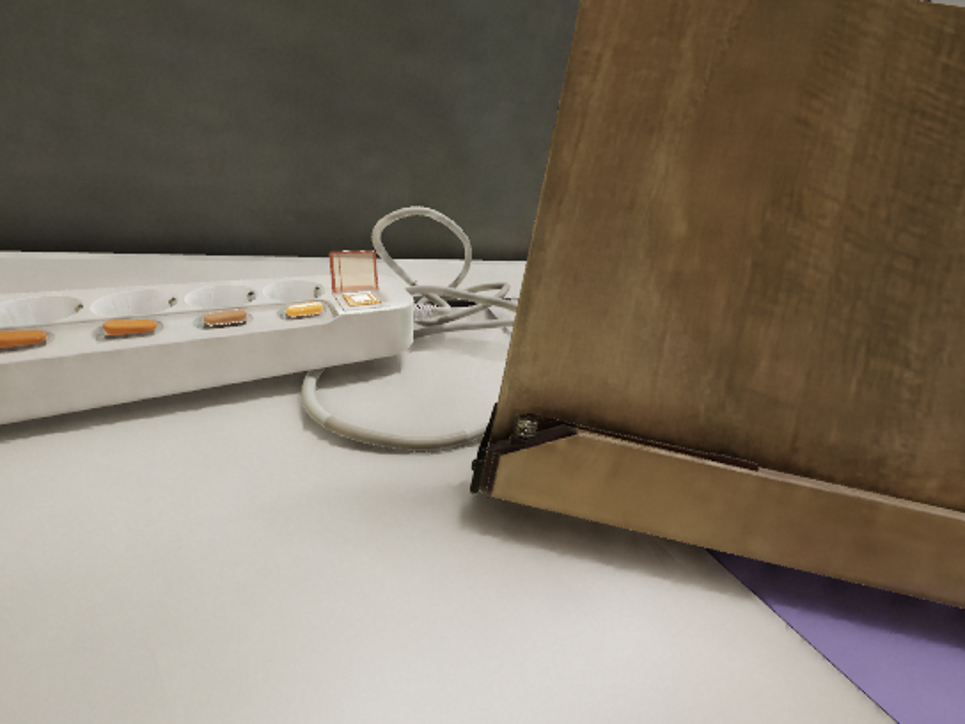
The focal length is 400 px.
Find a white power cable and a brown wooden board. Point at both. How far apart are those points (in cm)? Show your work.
White power cable: pixel (437, 300), depth ≈ 38.1 cm
Brown wooden board: pixel (832, 345), depth ≈ 18.8 cm
Offset in the image plane ≈ 21.2 cm
Depth offset = 38.1 − 18.8 = 19.3 cm
Total distance = √(offset in the image plane² + depth offset²) = √(21.2² + 19.3²) = 28.7 cm
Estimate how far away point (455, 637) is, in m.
0.144
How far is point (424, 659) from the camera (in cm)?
13.6
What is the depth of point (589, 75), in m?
0.195
